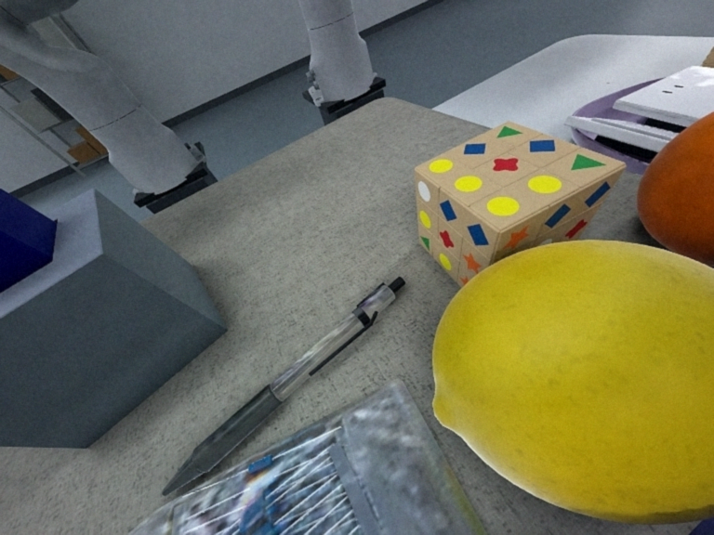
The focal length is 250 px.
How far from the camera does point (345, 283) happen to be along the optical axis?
0.509 feet

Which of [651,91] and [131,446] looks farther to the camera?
[651,91]

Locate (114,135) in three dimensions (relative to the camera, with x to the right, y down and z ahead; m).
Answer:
(-0.469, -0.256, 0.476)

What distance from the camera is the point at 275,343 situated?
14.2 centimetres

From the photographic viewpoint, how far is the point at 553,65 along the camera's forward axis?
14.44 inches

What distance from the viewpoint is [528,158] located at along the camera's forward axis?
0.102 m

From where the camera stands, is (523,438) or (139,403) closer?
(523,438)

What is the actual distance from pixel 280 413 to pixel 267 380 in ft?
0.062

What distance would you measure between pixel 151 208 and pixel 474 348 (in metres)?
0.732

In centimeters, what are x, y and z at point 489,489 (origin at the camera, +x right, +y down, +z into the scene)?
(4.6, 7.8, 8.6)

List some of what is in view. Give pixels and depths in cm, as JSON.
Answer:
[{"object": "yellow lemon", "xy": [607, 414], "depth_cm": 4.4}, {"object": "puzzle cube", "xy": [516, 176], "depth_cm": 9.7}, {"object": "white switch panel", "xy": [622, 135], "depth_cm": 18.5}, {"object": "grey block", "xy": [63, 351], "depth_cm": 10.4}, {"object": "pen", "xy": [362, 316], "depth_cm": 12.8}]

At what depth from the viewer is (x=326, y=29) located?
0.526 m

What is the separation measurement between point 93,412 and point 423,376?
0.544ft

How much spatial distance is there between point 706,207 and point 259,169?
32.0 cm

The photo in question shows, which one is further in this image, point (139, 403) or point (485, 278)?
point (139, 403)

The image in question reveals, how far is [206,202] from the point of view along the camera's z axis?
268mm

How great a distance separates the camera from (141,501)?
11.1 centimetres

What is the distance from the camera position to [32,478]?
0.129 metres
